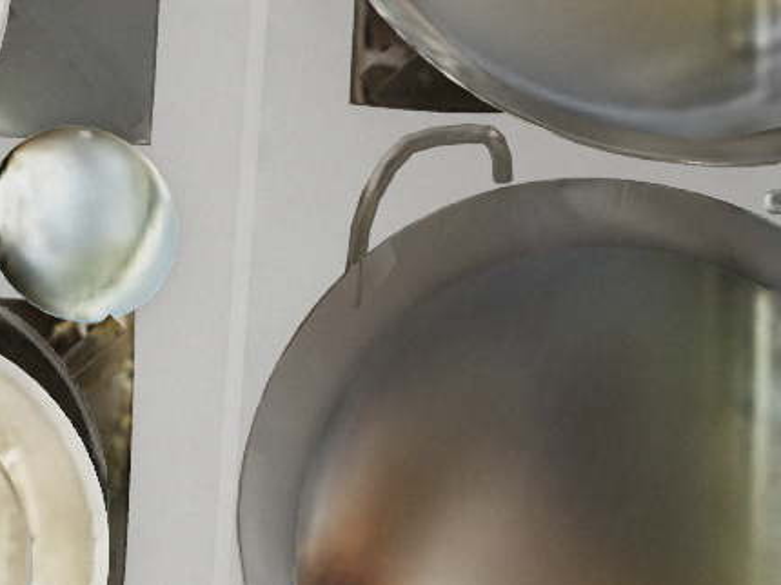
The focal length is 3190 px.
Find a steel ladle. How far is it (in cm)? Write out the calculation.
Position in the image: (82, 226)
Endpoints: (5, 275), (89, 127)
Span in pixels = √((89 - 5)² + (275 - 127)²) = 170 px
True span ≈ 10.6 cm
Depth = focal length · true span / span in pixels = 3190 · 10.6 / 170 = 198.9 cm
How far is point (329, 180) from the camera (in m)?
1.821
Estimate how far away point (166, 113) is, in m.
1.930
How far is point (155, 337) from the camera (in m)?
1.907
